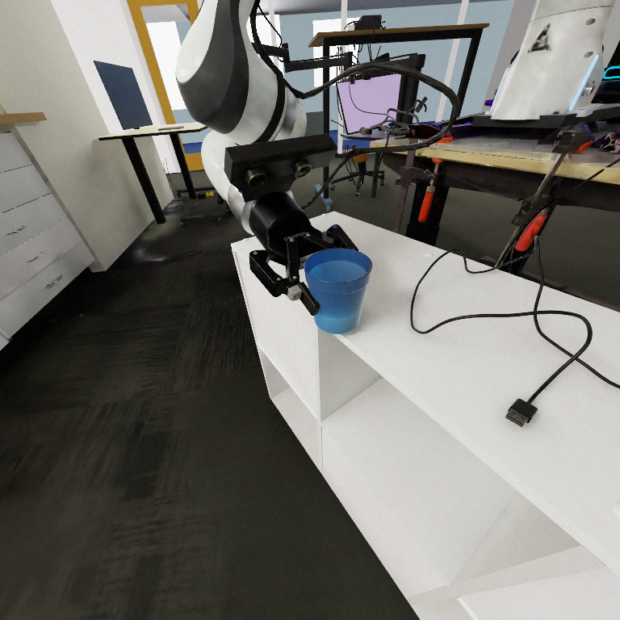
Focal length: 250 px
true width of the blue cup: 6.0 centimetres
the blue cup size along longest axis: 10.5 centimetres
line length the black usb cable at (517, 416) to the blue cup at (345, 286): 18.1 centimetres
